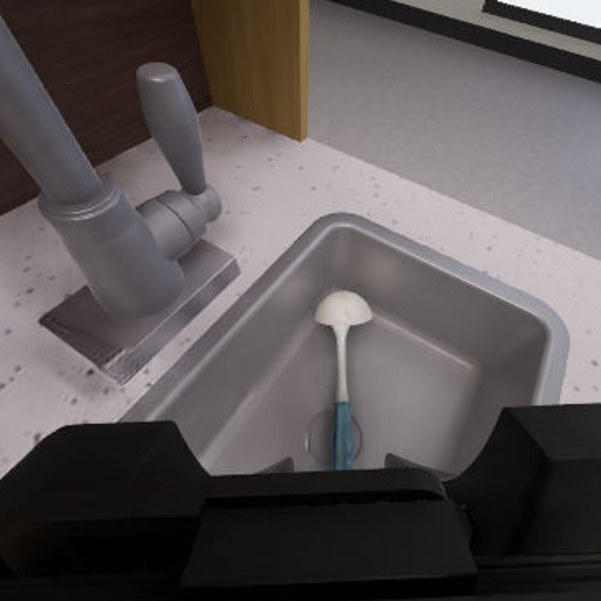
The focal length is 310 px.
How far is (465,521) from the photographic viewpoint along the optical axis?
0.058 metres

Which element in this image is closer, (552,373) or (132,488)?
(132,488)

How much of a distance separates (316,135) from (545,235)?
3.447 feet

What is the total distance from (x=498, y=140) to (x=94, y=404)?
1900 millimetres

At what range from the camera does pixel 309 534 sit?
3.2 cm

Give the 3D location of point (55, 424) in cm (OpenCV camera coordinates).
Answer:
(-11.0, 5.9, 15.8)

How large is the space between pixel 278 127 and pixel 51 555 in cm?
32.5

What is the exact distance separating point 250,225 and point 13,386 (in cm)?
15.7

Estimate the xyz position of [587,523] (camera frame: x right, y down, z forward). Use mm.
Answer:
(44, 34, 40)

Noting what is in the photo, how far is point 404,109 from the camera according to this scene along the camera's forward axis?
5.362ft

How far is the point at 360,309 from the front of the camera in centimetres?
23.3

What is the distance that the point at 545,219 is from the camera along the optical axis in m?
1.142

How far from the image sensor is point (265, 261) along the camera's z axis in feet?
0.706

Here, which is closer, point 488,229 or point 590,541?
point 590,541

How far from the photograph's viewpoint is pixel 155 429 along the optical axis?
50 mm

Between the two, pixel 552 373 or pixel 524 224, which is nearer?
pixel 552 373

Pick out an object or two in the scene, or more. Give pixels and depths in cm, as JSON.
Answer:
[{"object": "tap lever", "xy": [163, 122], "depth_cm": 14.6}]

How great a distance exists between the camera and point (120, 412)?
6.28 inches
